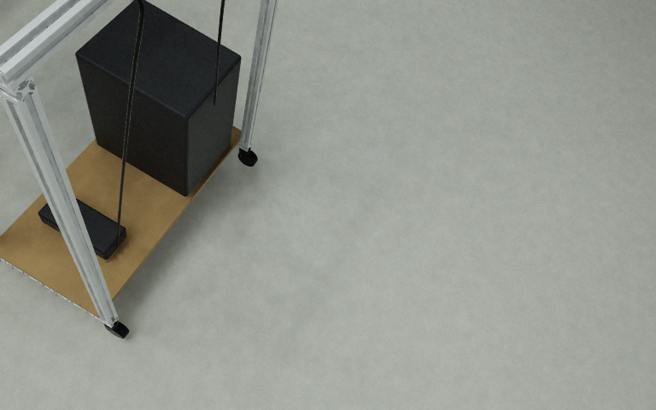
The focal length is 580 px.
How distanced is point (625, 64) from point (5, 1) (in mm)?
1657

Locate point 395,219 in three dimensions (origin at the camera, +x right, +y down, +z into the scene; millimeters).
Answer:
(151, 31, 1291)

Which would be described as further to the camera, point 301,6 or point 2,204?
point 301,6

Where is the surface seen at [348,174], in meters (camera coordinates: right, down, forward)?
(0.048, -0.069, 1.317)

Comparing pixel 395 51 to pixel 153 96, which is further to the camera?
pixel 395 51

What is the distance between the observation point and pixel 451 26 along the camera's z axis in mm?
1616

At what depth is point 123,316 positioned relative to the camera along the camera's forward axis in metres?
1.07

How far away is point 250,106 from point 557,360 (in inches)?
32.30

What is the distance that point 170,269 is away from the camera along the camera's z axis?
112.8 centimetres

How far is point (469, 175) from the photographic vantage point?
1.39m

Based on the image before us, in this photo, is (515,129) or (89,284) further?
(515,129)

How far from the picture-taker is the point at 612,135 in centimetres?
155.8

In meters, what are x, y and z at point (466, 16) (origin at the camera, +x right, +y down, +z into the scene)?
(0.394, -0.535, 1.647)

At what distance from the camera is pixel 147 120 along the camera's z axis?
0.94m

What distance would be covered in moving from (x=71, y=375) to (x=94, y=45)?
1.833 feet

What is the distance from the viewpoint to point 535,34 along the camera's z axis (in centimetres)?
167.6

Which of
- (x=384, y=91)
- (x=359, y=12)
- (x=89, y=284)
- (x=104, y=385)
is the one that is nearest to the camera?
(x=89, y=284)

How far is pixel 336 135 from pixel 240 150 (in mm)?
249

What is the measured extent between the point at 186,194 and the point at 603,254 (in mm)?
968

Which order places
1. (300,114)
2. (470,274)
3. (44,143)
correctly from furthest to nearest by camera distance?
(300,114) → (470,274) → (44,143)

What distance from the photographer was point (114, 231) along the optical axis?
1009mm

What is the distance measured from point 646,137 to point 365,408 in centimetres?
109.8

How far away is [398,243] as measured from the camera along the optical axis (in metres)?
1.26
